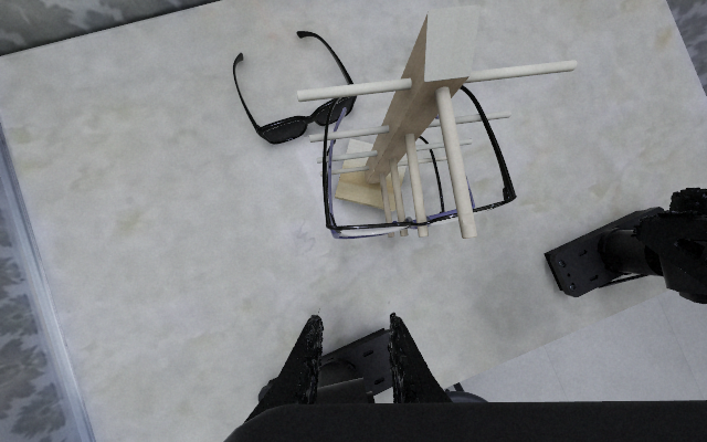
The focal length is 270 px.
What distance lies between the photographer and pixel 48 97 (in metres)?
0.38

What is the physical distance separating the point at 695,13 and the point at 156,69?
0.94 meters

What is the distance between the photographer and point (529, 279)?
0.42m

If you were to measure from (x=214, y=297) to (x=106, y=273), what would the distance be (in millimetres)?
152

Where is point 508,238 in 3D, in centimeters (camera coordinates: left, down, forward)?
(-24.5, 2.7, 42.3)

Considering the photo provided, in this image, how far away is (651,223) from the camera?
14.1 cm

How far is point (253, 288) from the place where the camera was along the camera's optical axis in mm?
388

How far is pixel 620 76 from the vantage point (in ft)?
1.50

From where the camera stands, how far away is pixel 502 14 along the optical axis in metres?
0.45

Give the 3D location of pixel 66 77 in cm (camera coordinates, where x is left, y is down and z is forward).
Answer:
(41.6, -20.8, 38.8)

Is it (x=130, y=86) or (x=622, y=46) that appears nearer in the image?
(x=130, y=86)

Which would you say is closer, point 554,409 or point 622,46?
point 554,409

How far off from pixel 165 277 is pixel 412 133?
1.271 feet

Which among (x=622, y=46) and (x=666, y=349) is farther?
(x=666, y=349)

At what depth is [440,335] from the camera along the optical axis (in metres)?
0.40

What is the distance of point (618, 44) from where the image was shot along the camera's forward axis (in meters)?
0.46

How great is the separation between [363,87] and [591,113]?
505 mm
